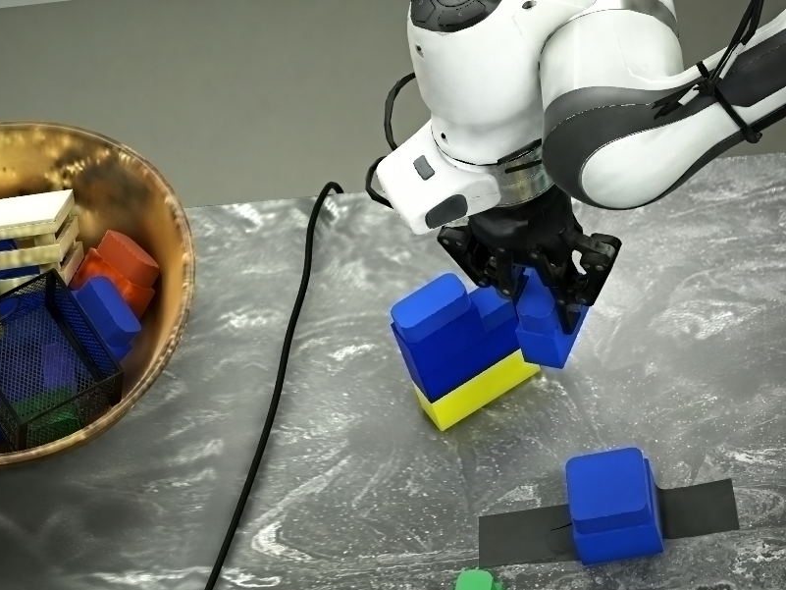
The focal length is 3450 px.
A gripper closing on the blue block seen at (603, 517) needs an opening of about 7 centimeters.
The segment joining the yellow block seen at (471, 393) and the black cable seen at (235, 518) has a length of 21 centimeters.
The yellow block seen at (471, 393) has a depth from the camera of 275 centimeters.
